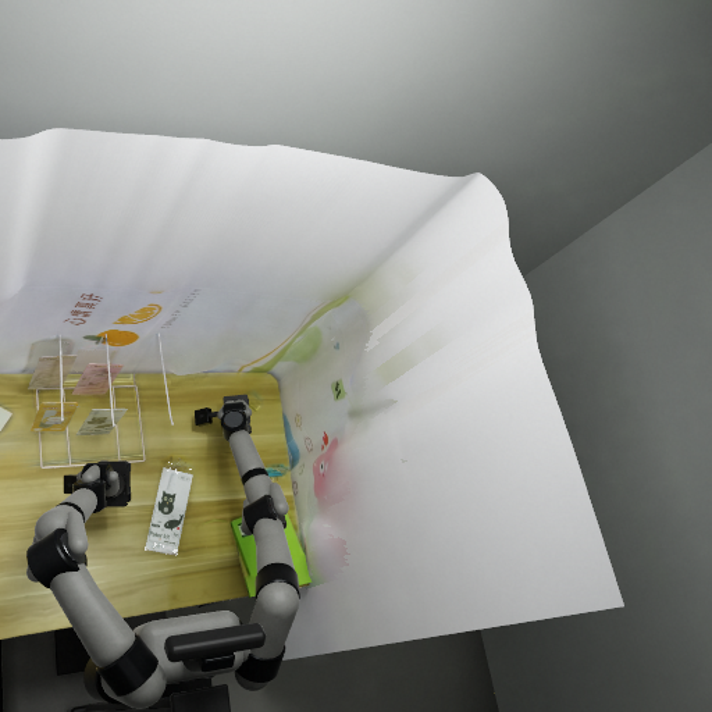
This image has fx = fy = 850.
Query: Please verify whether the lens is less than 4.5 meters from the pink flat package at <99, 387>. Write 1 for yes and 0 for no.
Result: 1
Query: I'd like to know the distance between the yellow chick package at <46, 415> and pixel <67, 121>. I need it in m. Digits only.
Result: 0.66
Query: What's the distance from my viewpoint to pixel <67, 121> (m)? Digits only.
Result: 1.68
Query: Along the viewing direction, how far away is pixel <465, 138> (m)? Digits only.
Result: 2.04
